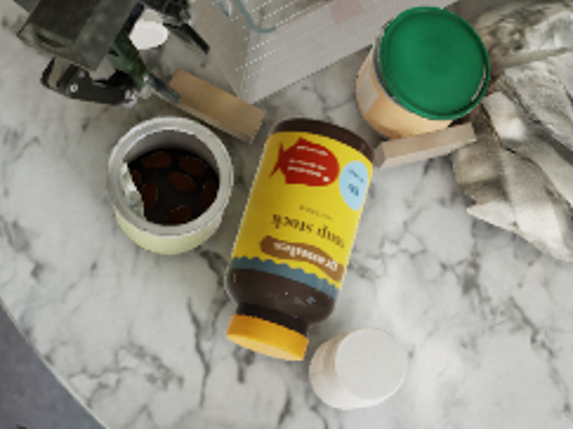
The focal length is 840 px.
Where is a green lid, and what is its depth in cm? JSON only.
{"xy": [423, 76], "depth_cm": 60.9}
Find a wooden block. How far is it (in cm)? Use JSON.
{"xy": [211, 109], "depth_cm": 64.1}
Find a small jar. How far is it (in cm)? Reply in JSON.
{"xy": [397, 119], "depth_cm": 63.1}
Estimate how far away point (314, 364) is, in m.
0.593
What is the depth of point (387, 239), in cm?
65.1
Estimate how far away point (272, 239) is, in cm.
56.0
